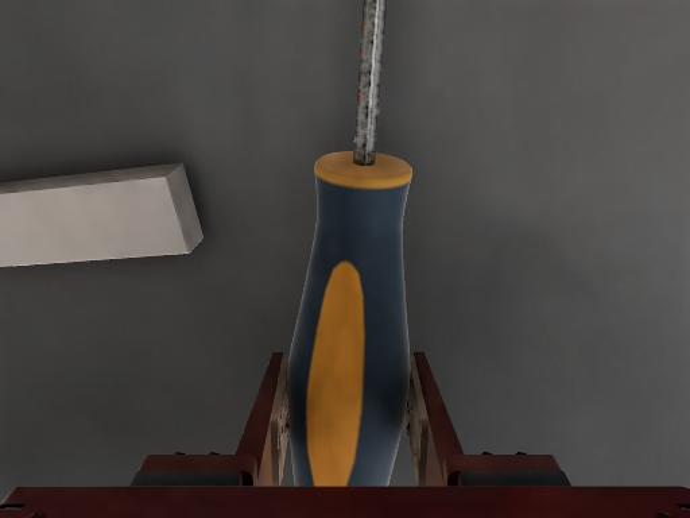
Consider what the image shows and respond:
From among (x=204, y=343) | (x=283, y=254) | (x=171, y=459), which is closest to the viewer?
(x=171, y=459)

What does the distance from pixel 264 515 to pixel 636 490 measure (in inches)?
2.97

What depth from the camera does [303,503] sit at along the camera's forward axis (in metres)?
0.13

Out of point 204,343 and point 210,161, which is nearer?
point 210,161

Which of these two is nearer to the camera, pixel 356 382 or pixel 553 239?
pixel 356 382

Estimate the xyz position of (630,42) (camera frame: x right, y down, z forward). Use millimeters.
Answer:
(82, -62, 185)

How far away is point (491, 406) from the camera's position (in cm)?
25.1

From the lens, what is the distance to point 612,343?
0.750 ft

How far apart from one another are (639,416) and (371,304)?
12.9 cm

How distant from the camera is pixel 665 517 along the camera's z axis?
0.407 ft

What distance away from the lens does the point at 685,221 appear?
0.671ft

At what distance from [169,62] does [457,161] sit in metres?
0.10

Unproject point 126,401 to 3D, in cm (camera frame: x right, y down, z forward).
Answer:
(-9.7, 6.3, 28.6)

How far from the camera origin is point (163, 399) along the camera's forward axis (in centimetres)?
28.2

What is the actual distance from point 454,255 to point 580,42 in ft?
0.26

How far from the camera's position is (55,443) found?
0.31 meters

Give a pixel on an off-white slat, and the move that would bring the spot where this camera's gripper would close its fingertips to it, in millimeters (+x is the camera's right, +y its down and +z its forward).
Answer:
[80, 215], offset (-96, -58, 14)

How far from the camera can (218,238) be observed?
24.0 cm
